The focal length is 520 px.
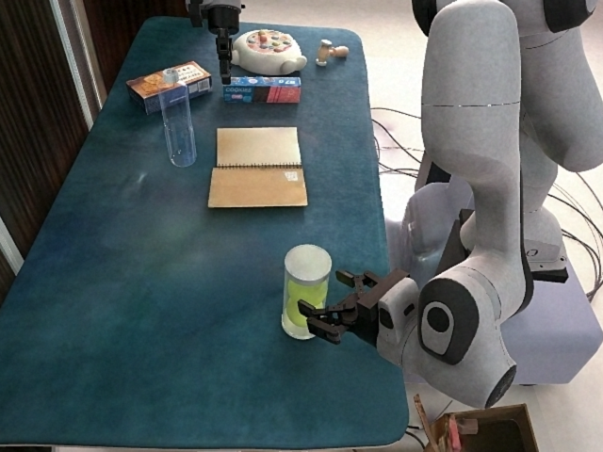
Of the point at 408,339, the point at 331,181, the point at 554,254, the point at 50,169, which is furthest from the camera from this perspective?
the point at 50,169

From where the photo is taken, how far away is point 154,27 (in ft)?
5.636

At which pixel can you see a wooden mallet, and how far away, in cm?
(325, 50), 156.8 cm

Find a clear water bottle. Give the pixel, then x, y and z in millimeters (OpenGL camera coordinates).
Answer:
(182, 148), at (-272, 178, -1206)

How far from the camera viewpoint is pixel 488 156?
0.567 meters

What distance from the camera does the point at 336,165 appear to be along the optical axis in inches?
50.60

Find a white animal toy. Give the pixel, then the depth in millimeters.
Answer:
(262, 57), 1536 millimeters

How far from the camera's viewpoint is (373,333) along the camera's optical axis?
75.6 centimetres

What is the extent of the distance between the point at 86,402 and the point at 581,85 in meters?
0.909

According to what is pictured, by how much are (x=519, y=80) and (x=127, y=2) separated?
157.3cm

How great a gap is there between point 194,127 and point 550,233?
0.886 meters

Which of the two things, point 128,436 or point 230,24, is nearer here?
point 128,436

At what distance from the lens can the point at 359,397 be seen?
2.858ft

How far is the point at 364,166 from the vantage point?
50.70 inches

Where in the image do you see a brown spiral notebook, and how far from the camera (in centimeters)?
[260,165], 125.9 centimeters

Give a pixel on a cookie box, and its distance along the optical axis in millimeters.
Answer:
[247,93], 1431 millimeters

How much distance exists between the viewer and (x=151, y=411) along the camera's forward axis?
84.4 cm

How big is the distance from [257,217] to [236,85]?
451mm

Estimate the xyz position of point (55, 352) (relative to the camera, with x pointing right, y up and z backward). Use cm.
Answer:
(-41.9, -21.6, -90.8)

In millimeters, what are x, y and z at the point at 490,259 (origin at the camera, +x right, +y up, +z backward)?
(254, -45, -693)

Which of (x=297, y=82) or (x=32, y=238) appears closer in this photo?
(x=32, y=238)

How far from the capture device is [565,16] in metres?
0.555
